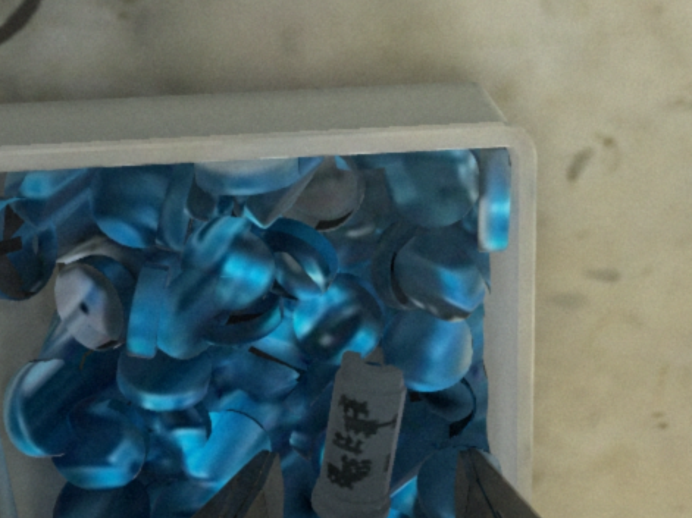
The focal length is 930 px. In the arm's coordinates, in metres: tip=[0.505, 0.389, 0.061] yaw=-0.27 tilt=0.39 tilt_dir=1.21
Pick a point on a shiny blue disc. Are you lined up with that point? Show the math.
Shiny blue disc: at (318, 263)
Where the gripper would land: (364, 385)
Gap right in the image ≈ -0.008 m
Gap up in the image ≈ 0.021 m
Image right, in the arm's axes = (cos(yaw), sin(yaw)) = (cos(-0.27), sin(-0.27)) = (0.964, -0.267)
Image up, in the arm's axes = (-sin(yaw), cos(yaw)) = (0.267, 0.964)
Move = gap right × image right + gap up × image up = -0.008 × (0.964, -0.267) + 0.021 × (0.267, 0.964) = (-0.002, 0.022) m
New position = tip + move = (0.505, 0.389) + (-0.002, 0.022) = (0.503, 0.411) m
Distance to move = √((-0.002)² + 0.022²) = 0.022 m
Lined up (within 0.02 m)? 0.022 ≥ 0.02, so no
